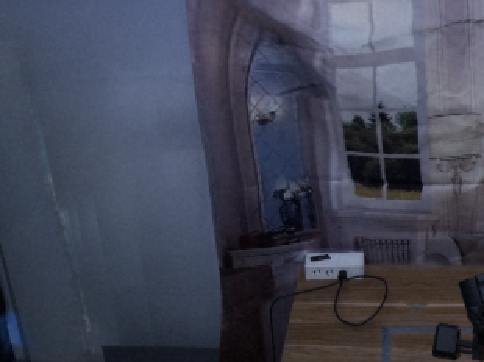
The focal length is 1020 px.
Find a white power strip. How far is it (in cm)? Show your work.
Pixel: (347, 269)
Opposite edges: (304, 266), (364, 266)
Size in the image = 364 - 304 = 60 px
Physical size ~ 14.4 cm
Distance from the camera = focal length * physical size / size in the image = 1020 * 14.4 / 60 = 244.8 cm
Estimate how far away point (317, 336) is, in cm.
229.1
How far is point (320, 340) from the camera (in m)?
2.275
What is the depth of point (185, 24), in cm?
301.1
